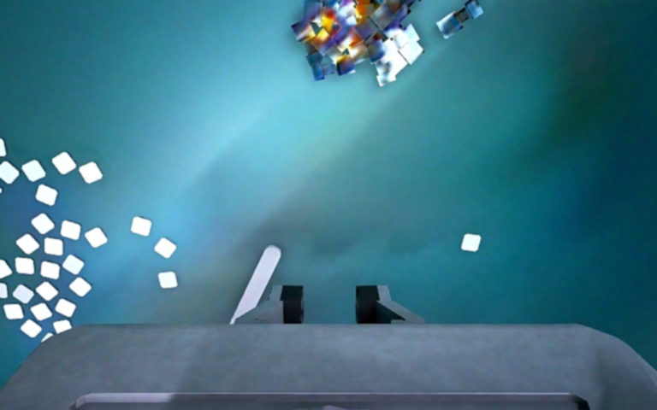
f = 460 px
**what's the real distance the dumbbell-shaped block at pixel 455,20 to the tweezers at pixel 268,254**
Roughly 5.9 inches.

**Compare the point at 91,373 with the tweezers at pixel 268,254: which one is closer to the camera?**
The point at 91,373 is closer.

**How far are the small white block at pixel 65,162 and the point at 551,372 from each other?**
Roughly 9.2 inches in a straight line.

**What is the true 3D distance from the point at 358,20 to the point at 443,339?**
Looks like 5.7 inches.

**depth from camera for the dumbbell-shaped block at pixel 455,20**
It's roughly 8.3 inches from the lens.

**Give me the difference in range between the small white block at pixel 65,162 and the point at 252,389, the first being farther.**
Approximately 3.9 inches.

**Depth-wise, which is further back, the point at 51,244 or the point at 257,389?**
The point at 51,244, it's more distant.

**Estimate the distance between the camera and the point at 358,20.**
8.4 inches from the camera.

